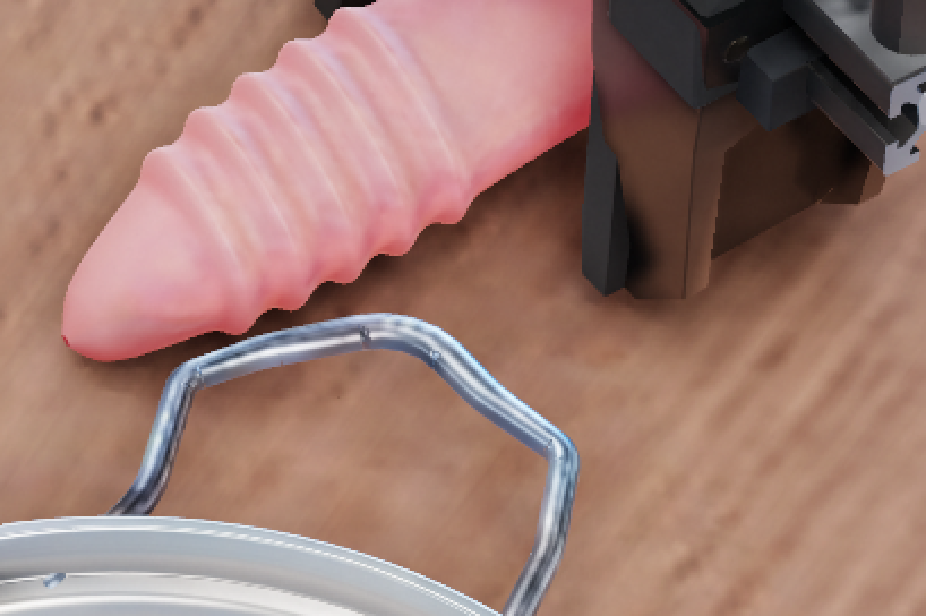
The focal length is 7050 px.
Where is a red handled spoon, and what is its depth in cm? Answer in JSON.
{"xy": [320, 123], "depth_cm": 58.4}
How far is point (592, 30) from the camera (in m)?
0.57
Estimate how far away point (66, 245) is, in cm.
59.6
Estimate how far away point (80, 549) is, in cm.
53.8
